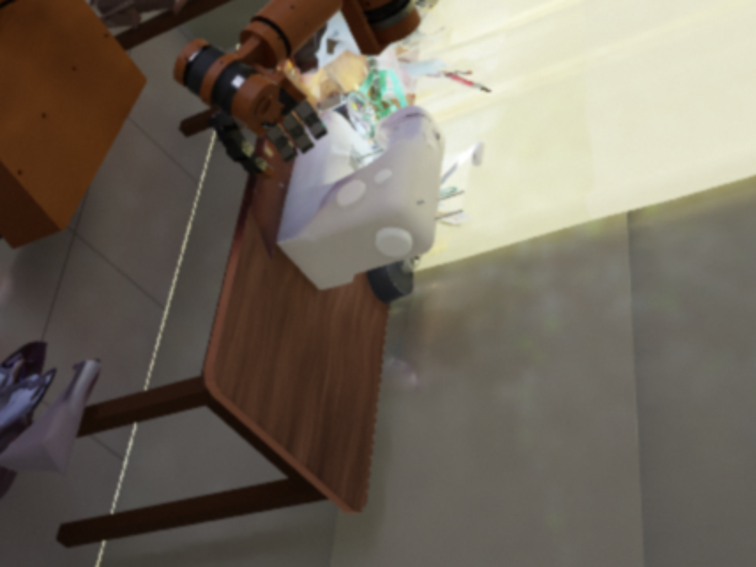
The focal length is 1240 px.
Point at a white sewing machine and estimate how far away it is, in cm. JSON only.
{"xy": [341, 211], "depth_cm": 239.4}
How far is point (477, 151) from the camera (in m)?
2.74
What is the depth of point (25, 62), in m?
2.80
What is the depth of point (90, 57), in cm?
299.1
